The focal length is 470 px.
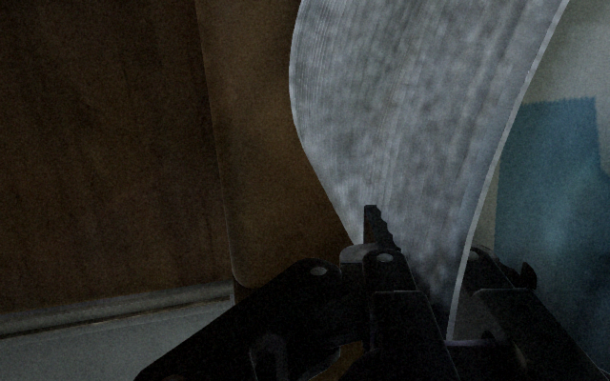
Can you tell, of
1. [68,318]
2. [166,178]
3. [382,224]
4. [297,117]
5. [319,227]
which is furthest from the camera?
[68,318]

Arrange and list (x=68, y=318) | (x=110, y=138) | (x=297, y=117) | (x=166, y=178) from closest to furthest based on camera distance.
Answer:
(x=297, y=117) → (x=110, y=138) → (x=166, y=178) → (x=68, y=318)

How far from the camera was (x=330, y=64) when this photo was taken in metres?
0.253

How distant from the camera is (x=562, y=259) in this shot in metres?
0.105

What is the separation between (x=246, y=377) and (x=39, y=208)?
0.991 metres

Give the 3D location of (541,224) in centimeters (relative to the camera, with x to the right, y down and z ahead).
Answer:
(5.7, 0.8, 11.3)

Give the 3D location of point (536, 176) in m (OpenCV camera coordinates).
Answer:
(0.058, -0.003, 0.117)

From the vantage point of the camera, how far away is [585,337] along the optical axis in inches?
3.99

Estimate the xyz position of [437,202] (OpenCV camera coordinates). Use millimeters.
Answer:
(29, 3, 103)

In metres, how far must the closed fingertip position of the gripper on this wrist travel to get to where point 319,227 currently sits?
0.334

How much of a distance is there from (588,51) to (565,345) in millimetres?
65

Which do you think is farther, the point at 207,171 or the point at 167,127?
the point at 207,171

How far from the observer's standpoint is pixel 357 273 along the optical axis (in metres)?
0.128

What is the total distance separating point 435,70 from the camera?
0.117m

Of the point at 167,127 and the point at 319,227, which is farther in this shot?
the point at 167,127

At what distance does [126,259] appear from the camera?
1.026m

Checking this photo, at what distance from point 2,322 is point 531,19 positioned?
1.205 m

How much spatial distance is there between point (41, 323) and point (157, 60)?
0.641 metres

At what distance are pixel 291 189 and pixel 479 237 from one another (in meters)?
0.333

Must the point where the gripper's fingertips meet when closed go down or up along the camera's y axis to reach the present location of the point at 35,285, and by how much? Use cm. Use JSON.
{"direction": "down", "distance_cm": 19.2}

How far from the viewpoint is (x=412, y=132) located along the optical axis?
127 mm

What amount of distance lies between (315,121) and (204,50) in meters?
0.183

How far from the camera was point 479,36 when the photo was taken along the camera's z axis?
0.096 meters

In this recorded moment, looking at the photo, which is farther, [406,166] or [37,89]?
[37,89]

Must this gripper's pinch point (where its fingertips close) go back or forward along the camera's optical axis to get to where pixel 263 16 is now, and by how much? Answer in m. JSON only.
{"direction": "forward", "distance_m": 0.221}

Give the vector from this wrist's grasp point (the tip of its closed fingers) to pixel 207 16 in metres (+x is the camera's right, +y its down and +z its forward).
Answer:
(-0.116, -0.162, 0.226)

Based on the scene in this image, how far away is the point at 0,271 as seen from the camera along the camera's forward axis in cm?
98.0
